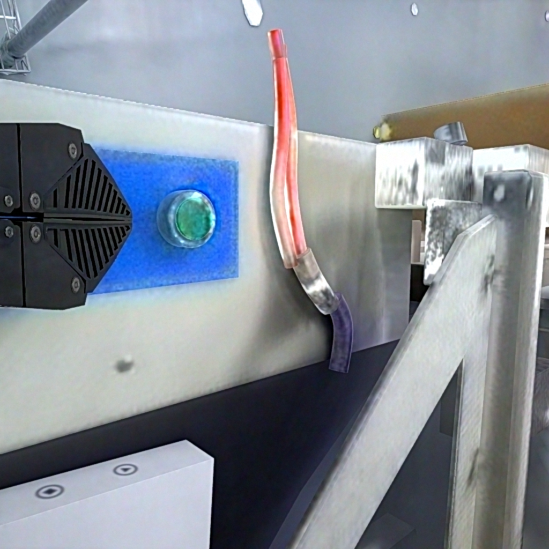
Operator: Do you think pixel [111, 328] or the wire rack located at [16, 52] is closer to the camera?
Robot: Pixel [111, 328].
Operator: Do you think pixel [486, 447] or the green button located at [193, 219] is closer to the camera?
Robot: The green button located at [193, 219].
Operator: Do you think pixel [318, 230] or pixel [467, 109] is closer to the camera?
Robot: Pixel [318, 230].
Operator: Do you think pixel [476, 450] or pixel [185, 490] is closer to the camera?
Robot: Pixel [185, 490].
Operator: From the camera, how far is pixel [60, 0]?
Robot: 0.551 meters.
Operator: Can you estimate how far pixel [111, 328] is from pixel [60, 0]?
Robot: 0.502 meters.
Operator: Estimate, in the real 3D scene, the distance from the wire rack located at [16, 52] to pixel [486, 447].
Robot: 0.829 meters.
